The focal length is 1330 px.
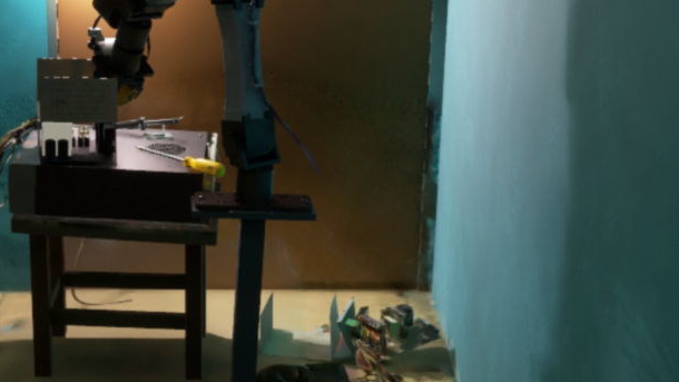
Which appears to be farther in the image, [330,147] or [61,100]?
[330,147]

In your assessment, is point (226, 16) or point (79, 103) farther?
point (79, 103)

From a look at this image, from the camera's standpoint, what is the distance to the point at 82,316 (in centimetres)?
255.8

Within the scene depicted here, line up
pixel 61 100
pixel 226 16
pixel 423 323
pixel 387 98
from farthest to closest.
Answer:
pixel 387 98 > pixel 423 323 > pixel 61 100 > pixel 226 16

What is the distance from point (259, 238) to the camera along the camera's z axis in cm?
227.5

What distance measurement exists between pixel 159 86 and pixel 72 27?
223mm

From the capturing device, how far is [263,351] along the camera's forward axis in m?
2.73

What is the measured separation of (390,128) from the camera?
2.97 metres

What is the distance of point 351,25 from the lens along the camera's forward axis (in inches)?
113.84

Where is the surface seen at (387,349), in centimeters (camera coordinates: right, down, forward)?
(9.8, 32.0, 268.9)

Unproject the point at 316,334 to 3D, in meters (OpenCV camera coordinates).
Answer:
(-0.048, 0.305, 2.820)

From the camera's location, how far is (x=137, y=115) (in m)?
2.91

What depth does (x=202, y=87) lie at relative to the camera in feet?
9.54

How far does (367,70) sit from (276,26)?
0.735 feet

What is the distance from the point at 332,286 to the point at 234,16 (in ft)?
3.39

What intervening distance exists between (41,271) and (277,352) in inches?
20.33

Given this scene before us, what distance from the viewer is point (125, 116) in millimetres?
2912
